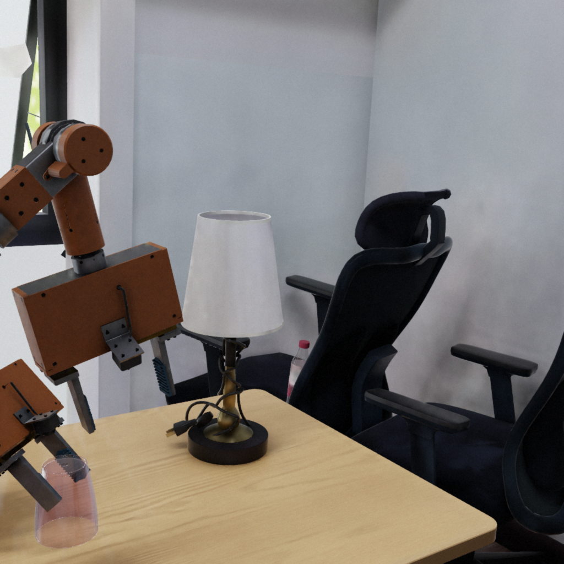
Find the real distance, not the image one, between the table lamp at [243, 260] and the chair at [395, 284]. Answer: Close to 0.97 m.
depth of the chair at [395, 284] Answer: Close to 1.99 m.
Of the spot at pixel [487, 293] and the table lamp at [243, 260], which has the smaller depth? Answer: Going with the table lamp at [243, 260].
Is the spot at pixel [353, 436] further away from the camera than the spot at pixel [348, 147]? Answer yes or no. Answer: No.
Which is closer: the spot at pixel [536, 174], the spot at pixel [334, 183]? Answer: The closer one is the spot at pixel [536, 174].
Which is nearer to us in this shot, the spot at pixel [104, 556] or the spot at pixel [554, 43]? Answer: The spot at pixel [104, 556] is the nearer one.
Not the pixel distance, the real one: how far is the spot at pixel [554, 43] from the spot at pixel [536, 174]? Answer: 0.36 m or so.
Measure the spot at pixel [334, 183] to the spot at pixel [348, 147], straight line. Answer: roughly 0.14 m
